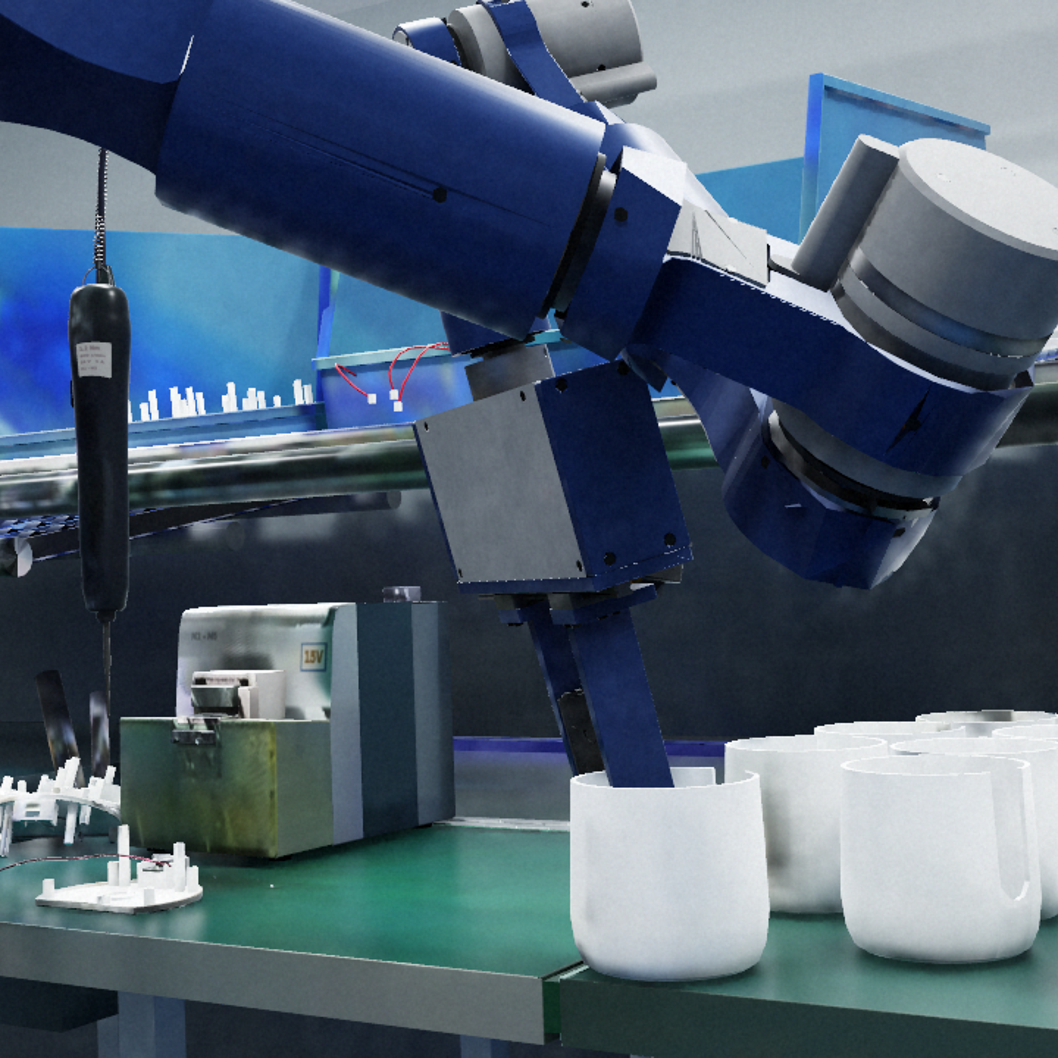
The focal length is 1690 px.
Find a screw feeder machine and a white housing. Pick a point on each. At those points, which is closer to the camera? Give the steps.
Screw feeder machine: at (372, 678), depth ≈ 104.2 cm
White housing: at (639, 905), depth ≈ 64.7 cm
Depths: 64.7 < 104.2
Closer: white housing
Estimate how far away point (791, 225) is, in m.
1.552
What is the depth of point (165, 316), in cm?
159.9
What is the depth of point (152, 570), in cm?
232.3
